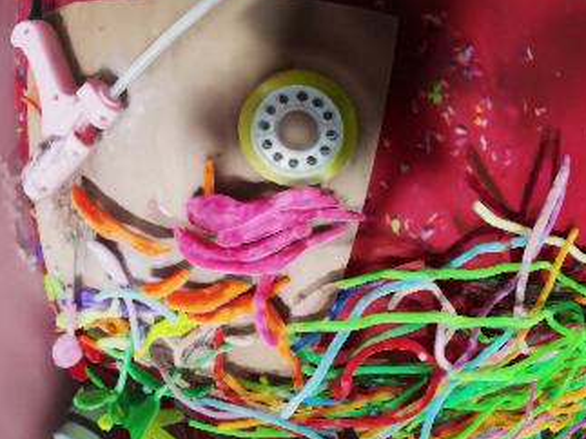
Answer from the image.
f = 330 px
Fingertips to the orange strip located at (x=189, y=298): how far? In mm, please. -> 116 millimetres
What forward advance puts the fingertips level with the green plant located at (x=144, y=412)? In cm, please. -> 12.3 centimetres
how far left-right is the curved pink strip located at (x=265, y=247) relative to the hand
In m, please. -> right 0.018 metres
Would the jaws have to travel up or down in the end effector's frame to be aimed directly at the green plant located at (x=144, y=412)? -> down
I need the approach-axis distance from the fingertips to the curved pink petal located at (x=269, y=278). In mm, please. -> 82 millimetres
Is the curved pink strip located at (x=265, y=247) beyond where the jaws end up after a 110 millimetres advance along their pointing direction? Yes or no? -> no
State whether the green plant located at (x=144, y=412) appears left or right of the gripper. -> left
